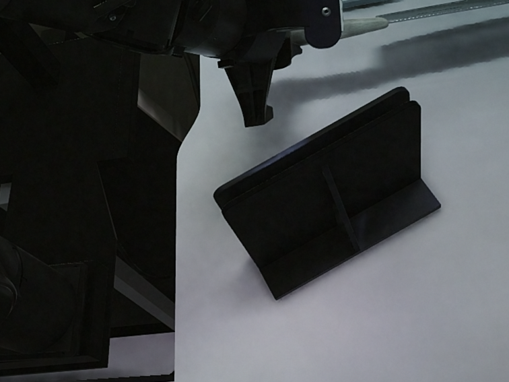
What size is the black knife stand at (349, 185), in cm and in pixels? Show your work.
Real size ≈ 15.8 cm
Edges: (243, 245), (420, 145)
Apparent size = √((420 - 243)² + (245 - 145)²) = 203 px
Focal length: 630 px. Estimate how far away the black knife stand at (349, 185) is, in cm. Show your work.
Distance = focal length × real size / apparent size = 630 × 15.8 / 203 = 49.0 cm
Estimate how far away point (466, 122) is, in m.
0.56
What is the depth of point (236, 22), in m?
0.42
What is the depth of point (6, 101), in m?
0.70
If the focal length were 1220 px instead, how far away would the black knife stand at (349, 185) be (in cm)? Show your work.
Distance = focal length × real size / apparent size = 1220 × 15.8 / 203 = 95.0 cm
